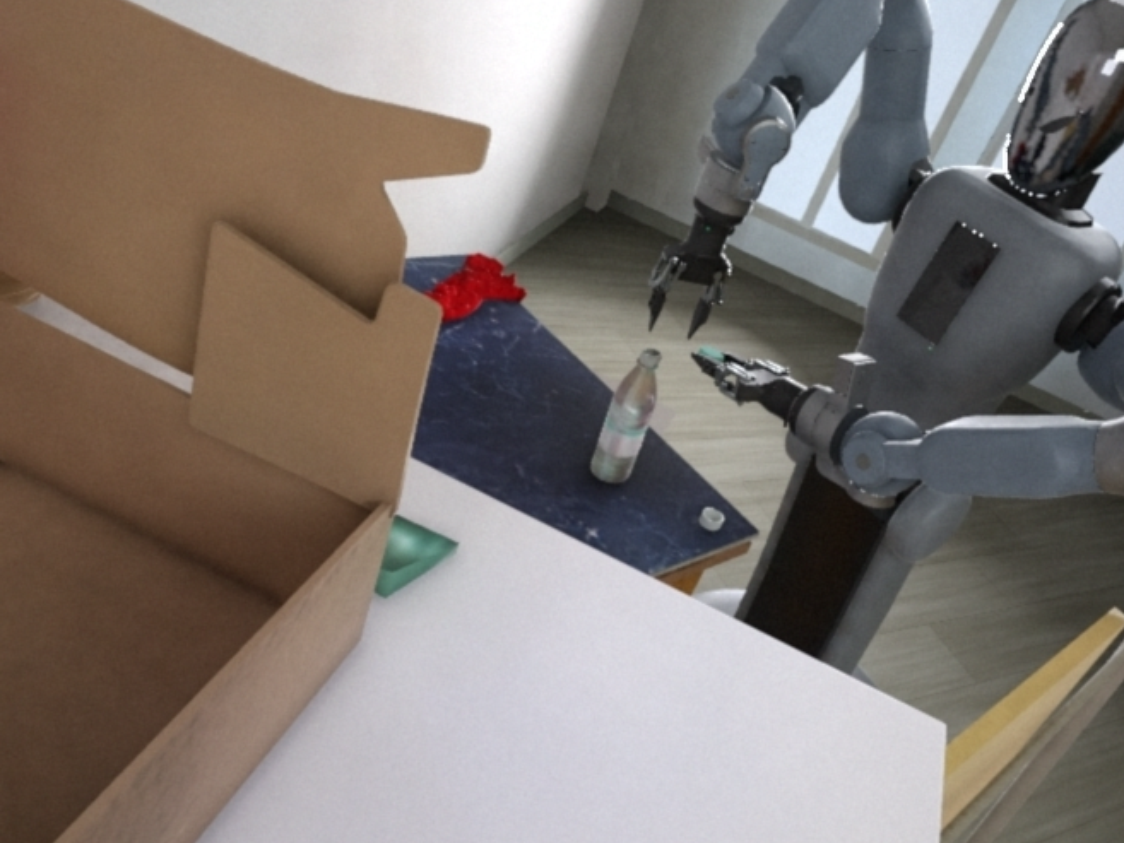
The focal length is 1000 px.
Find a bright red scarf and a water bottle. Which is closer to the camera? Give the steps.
Bright red scarf: at (476, 288), depth ≈ 173.4 cm
Water bottle: at (618, 457), depth ≈ 141.5 cm
Comparison: 141.5 < 173.4
Closer to the camera: water bottle
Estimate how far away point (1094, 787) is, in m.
2.386
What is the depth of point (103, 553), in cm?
53.4
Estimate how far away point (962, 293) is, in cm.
125.4
